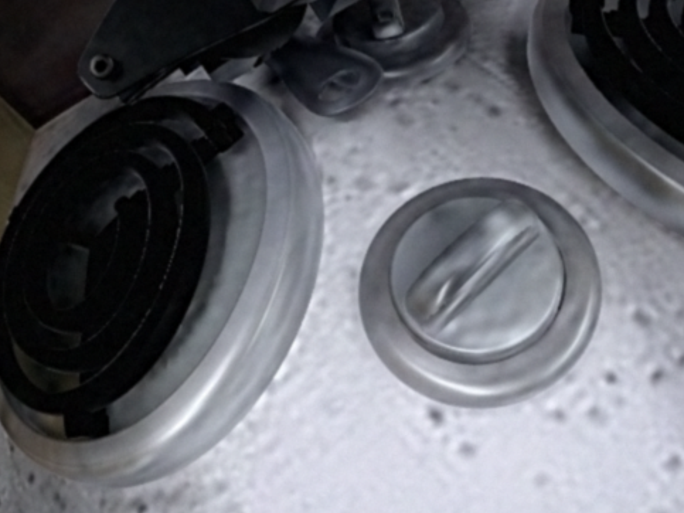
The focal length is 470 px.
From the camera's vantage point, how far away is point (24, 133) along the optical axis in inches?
7.73

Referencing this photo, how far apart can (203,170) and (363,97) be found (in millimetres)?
48

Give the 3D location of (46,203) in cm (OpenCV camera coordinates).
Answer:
(-10.3, -1.9, 14.2)

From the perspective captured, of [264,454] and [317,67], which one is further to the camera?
[317,67]

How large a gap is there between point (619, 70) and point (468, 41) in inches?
2.10

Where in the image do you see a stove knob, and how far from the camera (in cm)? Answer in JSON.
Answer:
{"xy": [475, 261], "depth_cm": 8.2}

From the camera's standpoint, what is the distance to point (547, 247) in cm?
8.8

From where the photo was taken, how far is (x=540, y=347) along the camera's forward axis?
0.09 metres

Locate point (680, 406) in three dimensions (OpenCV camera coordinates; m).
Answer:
(0.069, 0.030, 0.075)

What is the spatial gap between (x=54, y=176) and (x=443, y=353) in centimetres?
14.0

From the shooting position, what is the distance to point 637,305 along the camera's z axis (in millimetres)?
87

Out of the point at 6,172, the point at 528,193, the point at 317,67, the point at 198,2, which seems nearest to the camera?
the point at 198,2

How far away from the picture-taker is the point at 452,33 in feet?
0.44

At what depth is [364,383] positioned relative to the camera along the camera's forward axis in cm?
9.9

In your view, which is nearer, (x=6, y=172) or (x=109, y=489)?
(x=109, y=489)

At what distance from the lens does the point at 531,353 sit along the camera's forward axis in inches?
3.38

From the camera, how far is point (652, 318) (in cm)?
8.5

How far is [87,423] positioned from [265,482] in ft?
0.15

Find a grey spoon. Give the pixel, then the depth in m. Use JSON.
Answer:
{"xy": [306, 64], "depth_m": 0.142}
